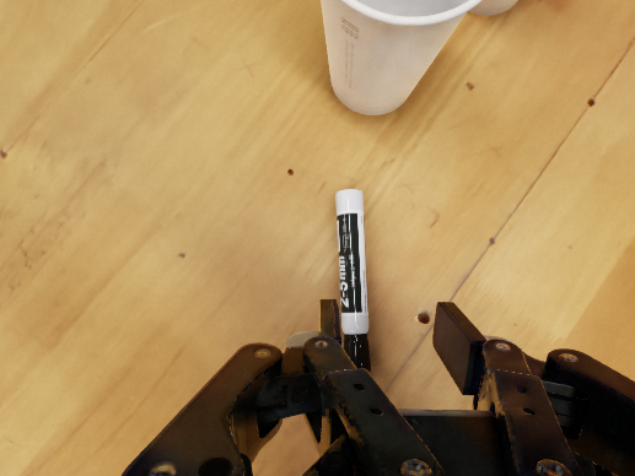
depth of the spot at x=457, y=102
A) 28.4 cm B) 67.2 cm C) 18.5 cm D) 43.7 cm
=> A
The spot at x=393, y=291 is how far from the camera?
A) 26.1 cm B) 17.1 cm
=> A
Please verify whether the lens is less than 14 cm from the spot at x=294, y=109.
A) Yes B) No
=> B
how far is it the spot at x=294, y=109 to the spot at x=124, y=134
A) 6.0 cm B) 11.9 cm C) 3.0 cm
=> B
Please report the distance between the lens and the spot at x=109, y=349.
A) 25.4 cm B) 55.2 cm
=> A
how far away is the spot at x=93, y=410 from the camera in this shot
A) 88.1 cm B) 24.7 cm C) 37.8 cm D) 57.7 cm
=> B
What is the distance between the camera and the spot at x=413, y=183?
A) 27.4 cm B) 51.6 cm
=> A
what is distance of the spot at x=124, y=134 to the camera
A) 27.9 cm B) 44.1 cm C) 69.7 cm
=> A
